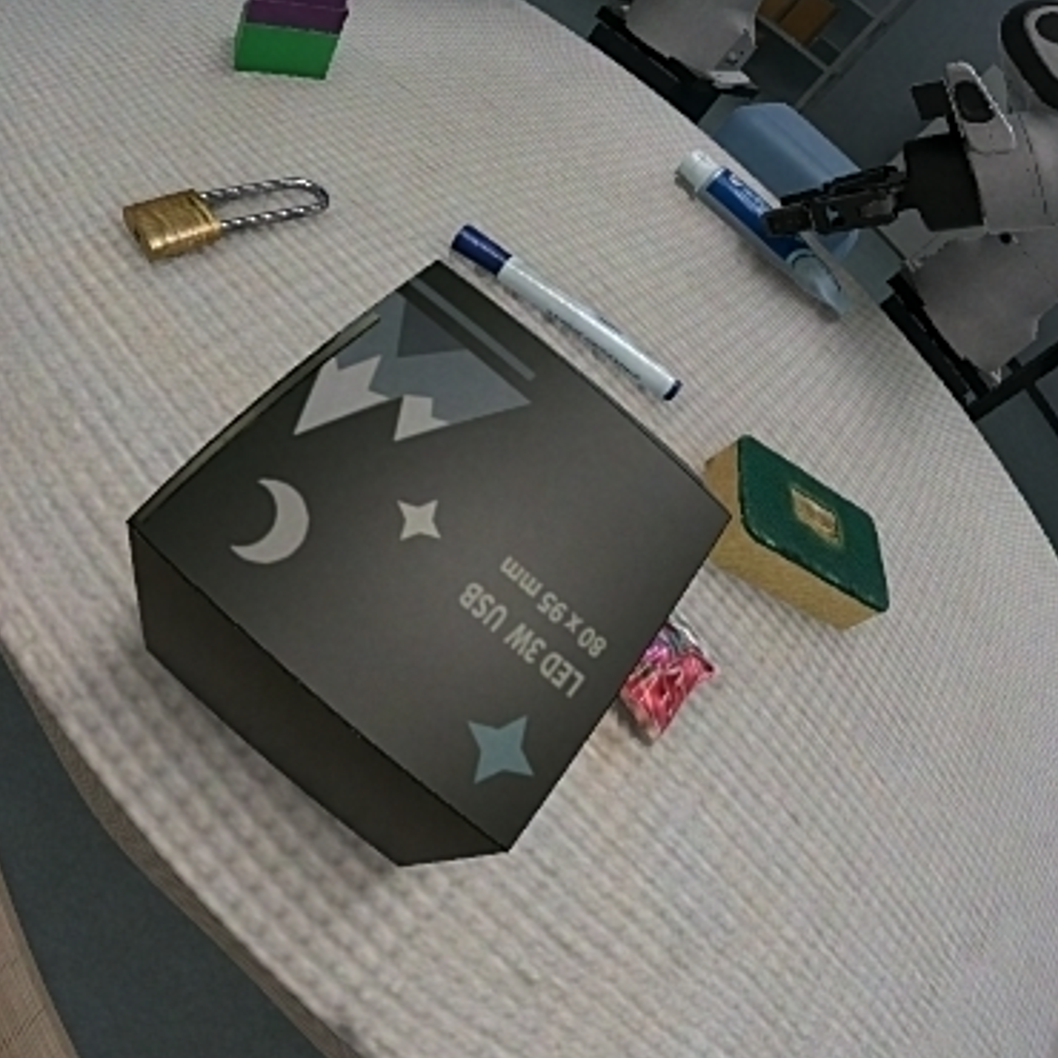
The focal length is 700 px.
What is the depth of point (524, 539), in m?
0.152
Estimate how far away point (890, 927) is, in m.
0.293
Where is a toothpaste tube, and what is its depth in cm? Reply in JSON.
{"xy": [799, 253], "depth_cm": 47.0}
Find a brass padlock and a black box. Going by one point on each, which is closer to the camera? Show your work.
Brass padlock: pixel (178, 213), depth ≈ 24.7 cm
Black box: pixel (396, 507), depth ≈ 14.5 cm
Compare the depths: 14.5 < 24.7
Answer: black box
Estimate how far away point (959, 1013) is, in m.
0.296
